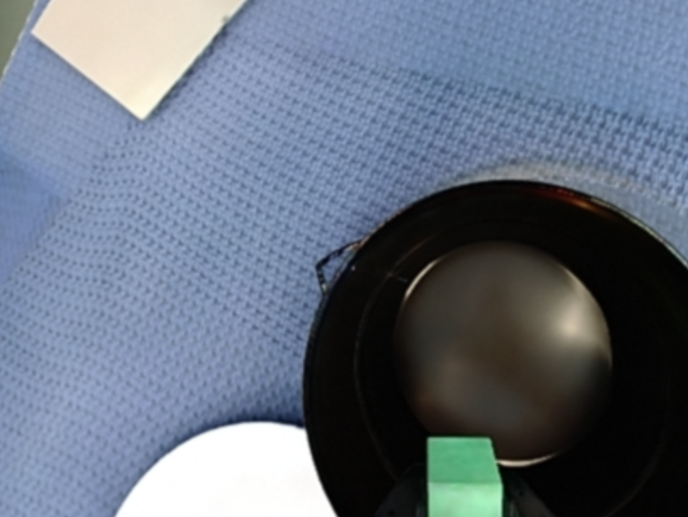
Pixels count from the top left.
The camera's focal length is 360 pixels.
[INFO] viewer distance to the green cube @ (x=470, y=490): 9.9 cm.
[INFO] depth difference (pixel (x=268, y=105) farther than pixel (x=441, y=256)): 5.8 cm.
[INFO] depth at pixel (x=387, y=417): 21.2 cm.
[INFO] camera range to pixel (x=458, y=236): 20.1 cm.
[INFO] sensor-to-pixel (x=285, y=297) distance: 27.3 cm.
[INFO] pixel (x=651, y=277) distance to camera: 13.1 cm.
